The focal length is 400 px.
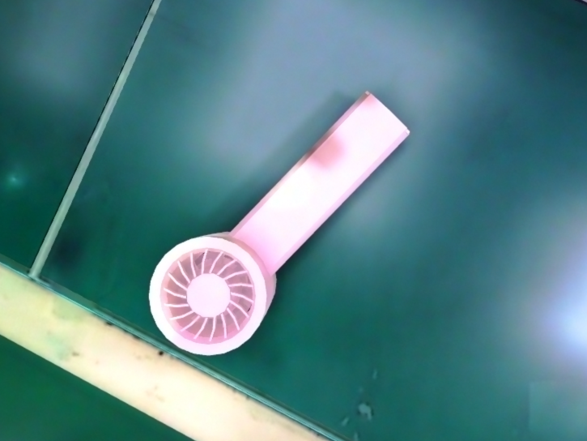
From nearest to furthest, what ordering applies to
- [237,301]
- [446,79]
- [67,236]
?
1. [237,301]
2. [446,79]
3. [67,236]

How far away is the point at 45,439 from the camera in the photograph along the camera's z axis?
0.27 m

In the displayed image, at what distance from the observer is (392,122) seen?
0.707ft

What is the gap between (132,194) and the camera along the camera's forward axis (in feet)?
0.84

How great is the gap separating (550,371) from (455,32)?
210 mm

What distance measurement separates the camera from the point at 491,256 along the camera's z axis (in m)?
0.24

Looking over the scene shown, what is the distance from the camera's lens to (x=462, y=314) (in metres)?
0.24

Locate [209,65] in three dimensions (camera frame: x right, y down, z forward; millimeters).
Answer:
(-52, -95, 246)

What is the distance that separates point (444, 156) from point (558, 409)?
0.17 m

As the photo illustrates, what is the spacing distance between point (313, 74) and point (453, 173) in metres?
0.10

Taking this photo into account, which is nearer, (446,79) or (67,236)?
(446,79)

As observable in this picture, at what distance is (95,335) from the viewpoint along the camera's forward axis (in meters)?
0.26

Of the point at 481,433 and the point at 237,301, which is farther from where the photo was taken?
the point at 481,433

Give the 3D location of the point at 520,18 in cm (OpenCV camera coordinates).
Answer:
(13.2, -11.8, 23.1)

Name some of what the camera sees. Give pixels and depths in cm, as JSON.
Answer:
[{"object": "fan housing", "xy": [250, 253], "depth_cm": 20.7}]

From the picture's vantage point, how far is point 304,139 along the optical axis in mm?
244

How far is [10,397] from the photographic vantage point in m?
0.27

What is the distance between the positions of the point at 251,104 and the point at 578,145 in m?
0.20
